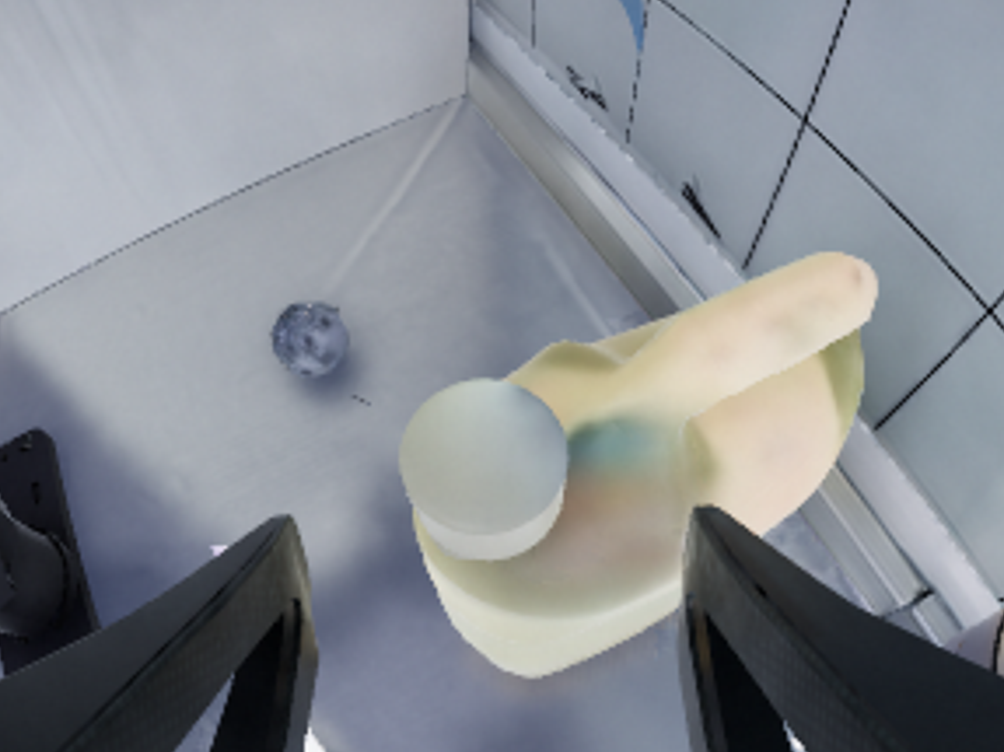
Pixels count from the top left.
Jaw opening for the steel wool ball seen at (302, 323)? Answer: 43 mm
From the camera, how far is the steel wool ball seen at (302, 323)? Answer: 388 mm
